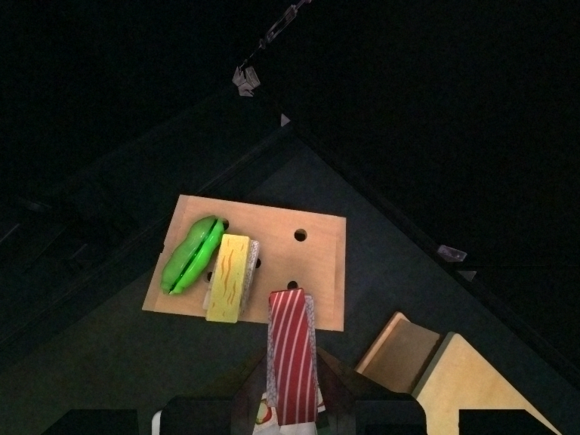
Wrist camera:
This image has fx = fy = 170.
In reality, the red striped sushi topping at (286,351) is 25 mm wide.
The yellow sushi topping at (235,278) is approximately 27 mm in width.
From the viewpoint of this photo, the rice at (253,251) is 173 mm away.
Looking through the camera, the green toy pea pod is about 174 mm away.
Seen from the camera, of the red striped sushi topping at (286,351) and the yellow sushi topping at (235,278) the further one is the yellow sushi topping.
